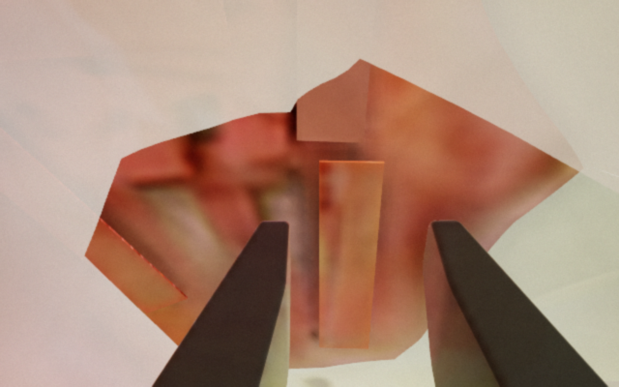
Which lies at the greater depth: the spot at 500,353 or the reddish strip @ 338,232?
reddish strip @ 338,232

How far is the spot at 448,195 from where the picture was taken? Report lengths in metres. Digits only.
0.115

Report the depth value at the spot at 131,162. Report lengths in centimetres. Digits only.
11.1

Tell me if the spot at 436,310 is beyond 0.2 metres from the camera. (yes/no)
No.

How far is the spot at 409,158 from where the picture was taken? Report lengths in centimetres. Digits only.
11.0

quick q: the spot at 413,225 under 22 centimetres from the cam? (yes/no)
Yes.

